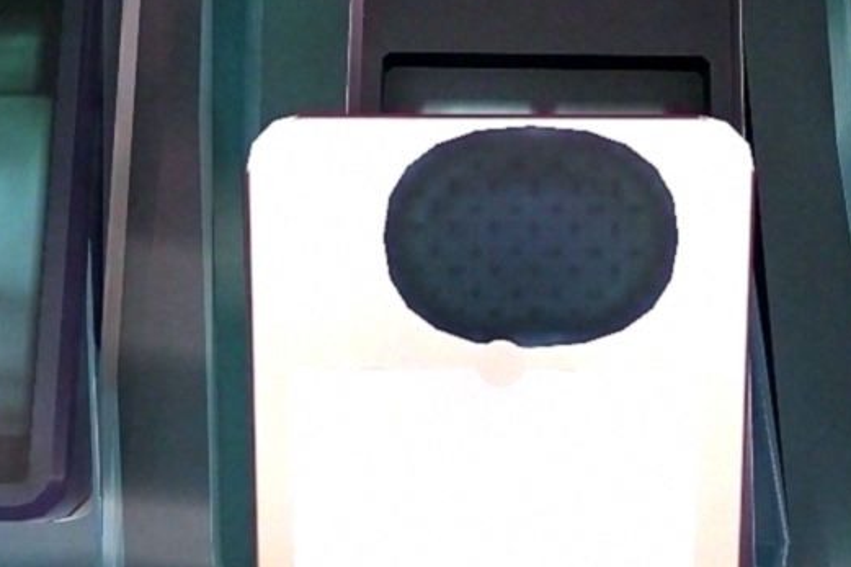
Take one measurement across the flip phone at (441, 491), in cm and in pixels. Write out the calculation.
Actual size ~ 5.2 cm
Endpoints: (253, 491), (744, 491)
Apparent size = 744 - 253 = 491 px
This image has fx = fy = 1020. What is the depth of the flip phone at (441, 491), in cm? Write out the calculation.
Distance = focal length * actual size / apparent size = 1020 * 5.2 / 491 = 10.8 cm
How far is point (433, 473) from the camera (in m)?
0.108
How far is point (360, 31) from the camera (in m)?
0.135
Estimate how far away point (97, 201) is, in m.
0.136
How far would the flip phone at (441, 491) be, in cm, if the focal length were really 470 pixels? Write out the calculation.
Distance = focal length * actual size / apparent size = 470 * 5.2 / 491 = 5.0 cm
